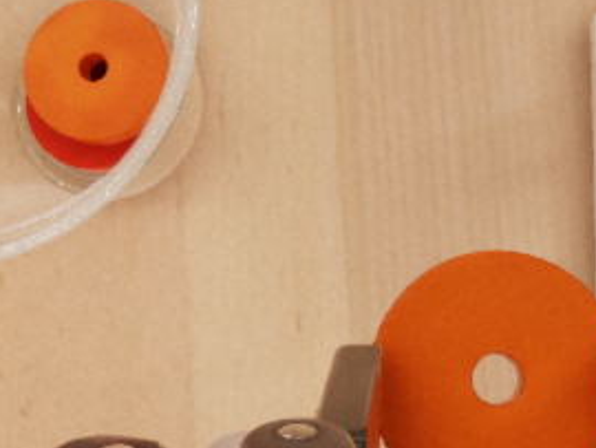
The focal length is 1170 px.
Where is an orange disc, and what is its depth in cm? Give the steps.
Pixel: (89, 115)
Endpoints: (67, 136), (120, 2)
Span in the image = sqrt((120 - 67)**2 + (136 - 2)**2) = 144 px
Real span ~ 3.7 cm
Depth = focal length * real span / span in the image = 1170 * 3.7 / 144 = 30.1 cm
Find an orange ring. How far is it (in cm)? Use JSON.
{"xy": [442, 424], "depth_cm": 16.4}
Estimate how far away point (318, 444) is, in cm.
12.0
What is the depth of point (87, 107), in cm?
29.5
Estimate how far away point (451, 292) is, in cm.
16.7
